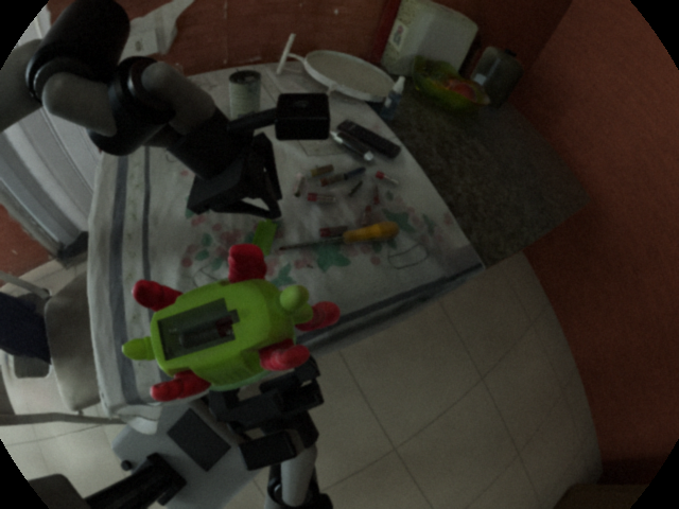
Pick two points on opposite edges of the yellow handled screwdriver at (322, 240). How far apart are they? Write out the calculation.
Actual span ≈ 19.7 cm
Edge pixels: (279, 248), (399, 228)
Span in pixels = sqrt((399 - 279)^2 + (248 - 228)^2) = 122 px
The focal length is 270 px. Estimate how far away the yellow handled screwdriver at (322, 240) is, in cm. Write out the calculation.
Distance from the camera = focal length * actual span / span in pixels = 270 * 19.7 / 122 = 43.6 cm
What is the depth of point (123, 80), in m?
0.09
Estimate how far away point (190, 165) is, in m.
0.19
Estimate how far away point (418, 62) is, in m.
0.74
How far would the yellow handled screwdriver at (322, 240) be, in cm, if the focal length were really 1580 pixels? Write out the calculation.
Distance from the camera = focal length * actual span / span in pixels = 1580 * 19.7 / 122 = 255.1 cm
